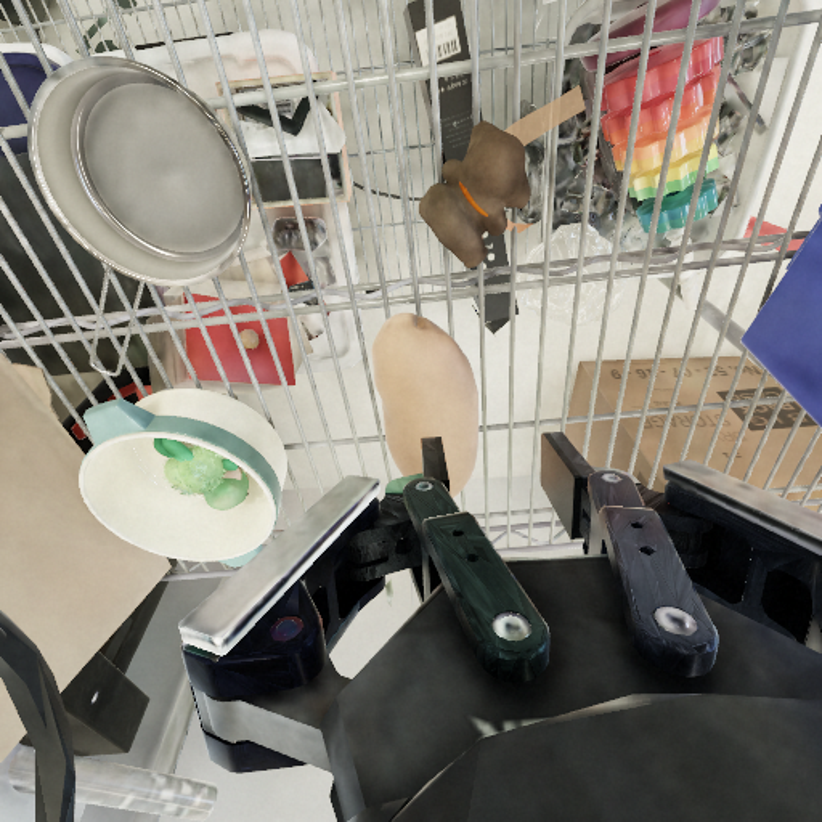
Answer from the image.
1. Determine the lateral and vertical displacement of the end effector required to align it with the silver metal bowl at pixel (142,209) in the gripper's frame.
left: 178 millimetres / up: 97 millimetres
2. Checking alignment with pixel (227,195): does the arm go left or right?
left
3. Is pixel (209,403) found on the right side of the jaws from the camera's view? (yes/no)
no
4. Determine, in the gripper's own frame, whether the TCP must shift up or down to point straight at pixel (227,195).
up
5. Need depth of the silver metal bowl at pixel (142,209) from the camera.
252 millimetres
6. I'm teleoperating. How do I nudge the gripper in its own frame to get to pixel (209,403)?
left: 165 millimetres / down: 21 millimetres / forward: 133 millimetres
